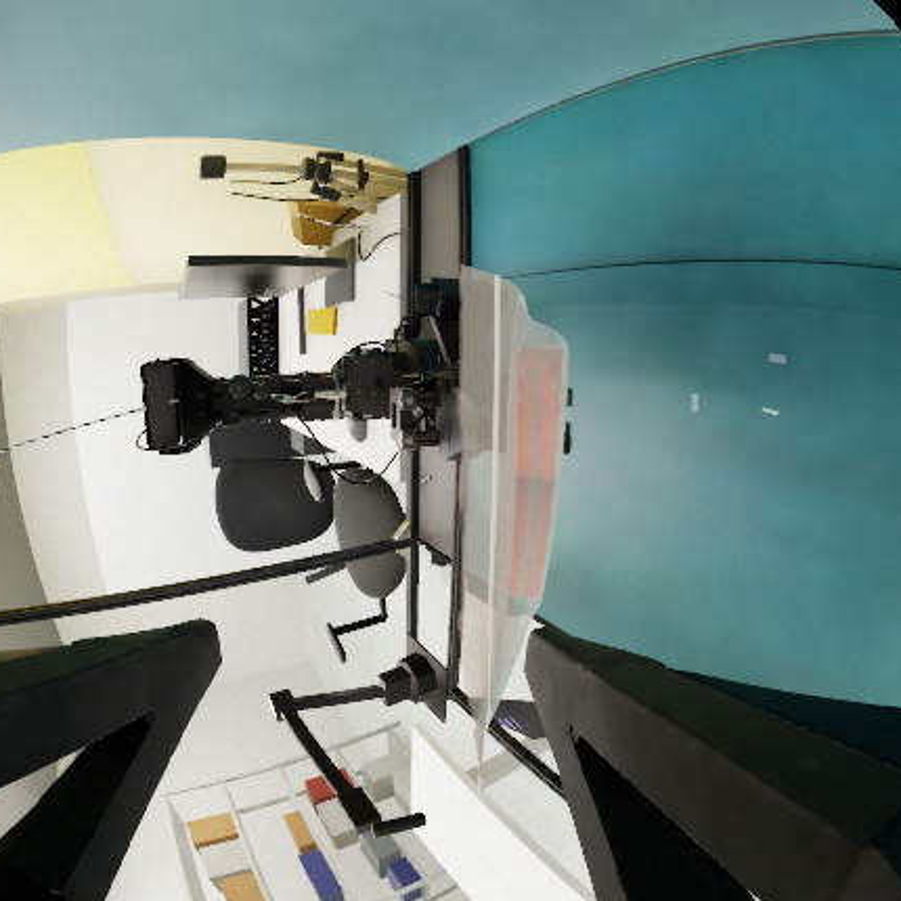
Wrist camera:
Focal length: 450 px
### from the fingertips, is the clear zip bag at <510, 403> under 80 mm away
Answer yes or no.
Yes.

### TCP to pixel <885, 621>, side/vertical/depth components? Reply in plain English.
It needs 413 mm right, 128 mm down and 111 mm forward.

### Fingertips to pixel <403, 426>: how far? Reply in plain English.
Around 269 mm to pixel <403, 426>.

### Looking at the image, is pixel <824, 493> situated on the gripper's left or right? Reply in plain English.
Pretty sure it's right.

### What is the depth gap between the gripper fingertips and pixel <824, 493>, along the approach direction only? Reply in plain English.
Pixel <824, 493>: 194 mm.

